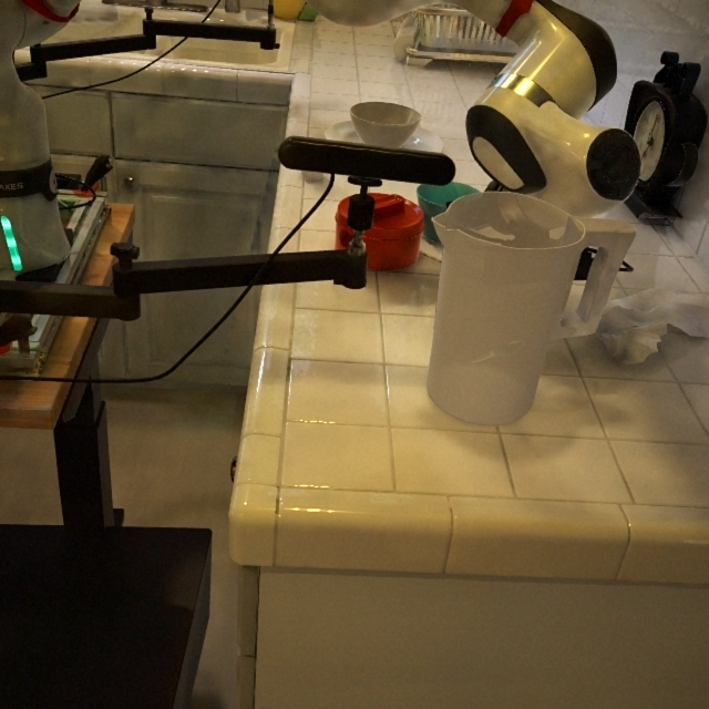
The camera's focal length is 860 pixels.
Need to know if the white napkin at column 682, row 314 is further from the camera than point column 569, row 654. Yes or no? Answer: Yes
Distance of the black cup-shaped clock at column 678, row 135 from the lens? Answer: 1269 mm
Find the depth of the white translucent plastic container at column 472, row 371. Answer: 841 mm
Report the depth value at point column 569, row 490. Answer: 805 mm
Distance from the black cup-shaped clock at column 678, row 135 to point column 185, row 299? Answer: 1292 mm
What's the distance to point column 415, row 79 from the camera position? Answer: 1944 mm
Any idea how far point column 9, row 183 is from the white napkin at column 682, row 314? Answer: 886 mm
